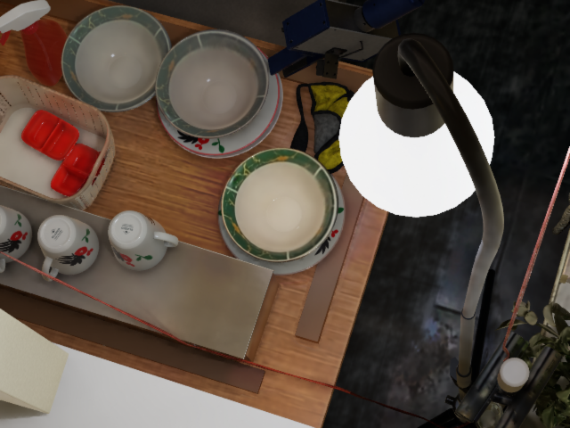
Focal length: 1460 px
For this image, is the surface at (308,7) less than 1 metre away from the camera? Return JSON. Answer: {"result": false}
For this image, determine the depth of the green rimmed bowl seen at (283,207). I need it in metres. Return JSON. Answer: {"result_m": 2.25}
Are the camera and the rooster mug seen at (131,232) separated by more than 1 metre? Return JSON. Answer: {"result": true}
